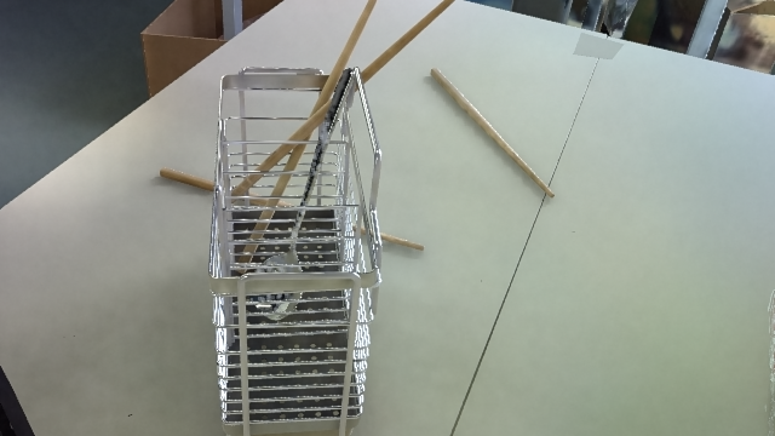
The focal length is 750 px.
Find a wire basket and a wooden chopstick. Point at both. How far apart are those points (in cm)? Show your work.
Wire basket: pixel (290, 372), depth ~ 47.0 cm
Wooden chopstick: pixel (507, 150), depth ~ 72.4 cm
Offset across the image ~ 24.0 cm
Depth offset = 72.4 - 47.0 = 25.4 cm
Distance = sqrt(offset across the image**2 + depth offset**2) = sqrt(24.0**2 + 25.4**2) = 34.9 cm
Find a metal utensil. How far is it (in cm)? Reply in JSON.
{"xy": [344, 85], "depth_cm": 44.7}
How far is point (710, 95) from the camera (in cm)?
86.4
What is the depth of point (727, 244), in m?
0.65
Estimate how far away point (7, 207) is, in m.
0.60
